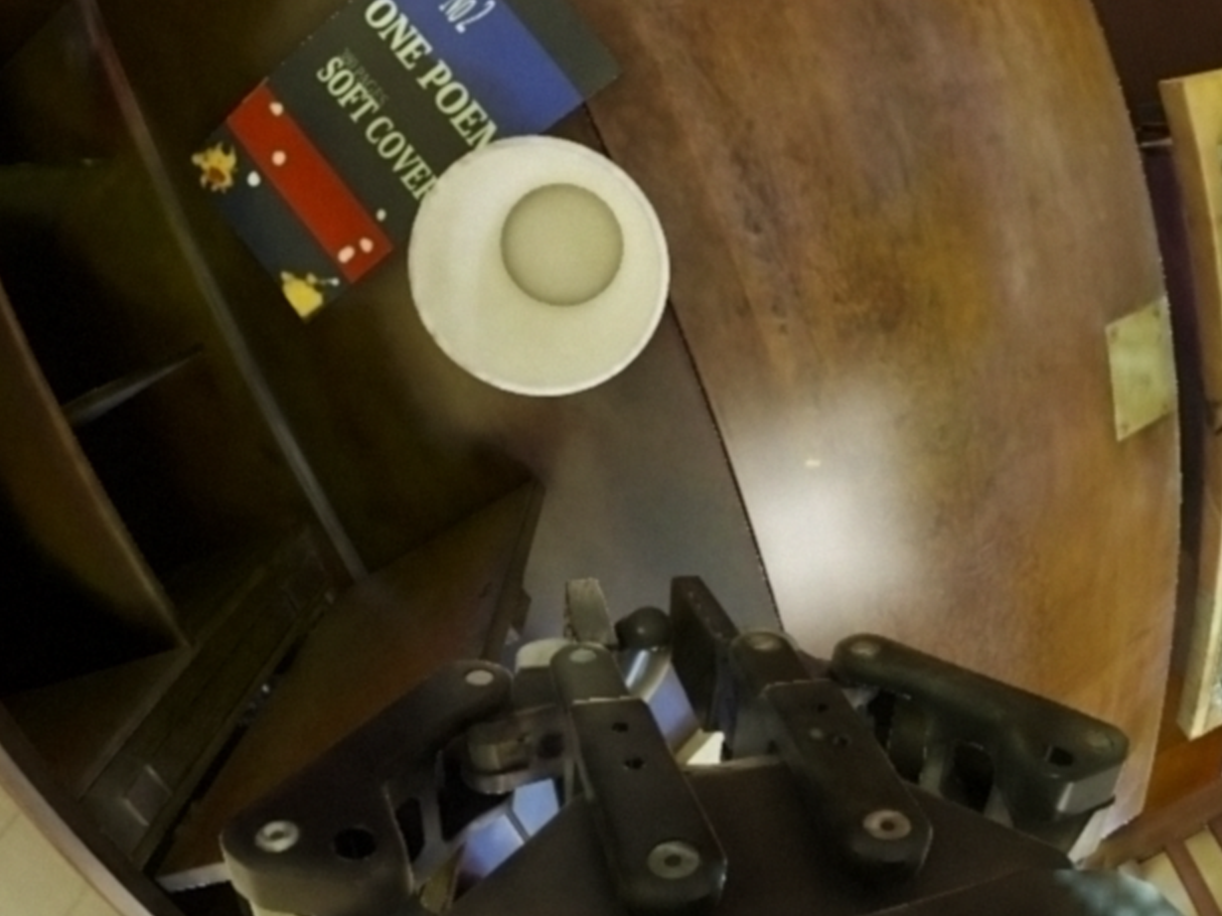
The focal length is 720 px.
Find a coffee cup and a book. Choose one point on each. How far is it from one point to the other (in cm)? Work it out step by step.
Coffee cup: at (520, 270), depth ~ 34.0 cm
Book: at (455, 23), depth ~ 27.6 cm
Offset in the image plane ~ 10.5 cm
Depth offset = 34.0 - 27.6 = 6.4 cm
Distance = sqrt(offset in the image plane**2 + depth offset**2) = sqrt(10.5**2 + 6.4**2) = 12.3 cm
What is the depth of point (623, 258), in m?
0.328
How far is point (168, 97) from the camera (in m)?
0.334
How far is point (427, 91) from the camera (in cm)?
29.1
